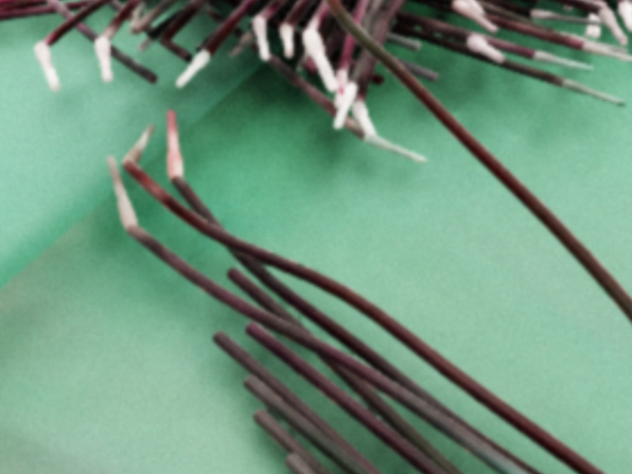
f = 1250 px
Say the depth of the spot at (190, 154). Measure in inches.
Depth: 13.6 inches.
Say the depth of the spot at (479, 292). Measure in inches.
Depth: 11.7 inches.
Say the depth of the spot at (574, 305). Measure in inches.
Depth: 11.6 inches.
Say the depth of the spot at (71, 337). Measure in inches.
Depth: 11.0 inches.
Say the depth of the spot at (538, 350). Measure in inches.
Depth: 11.1 inches.
Say the depth of the spot at (204, 222). Measure in inches.
Depth: 11.5 inches.
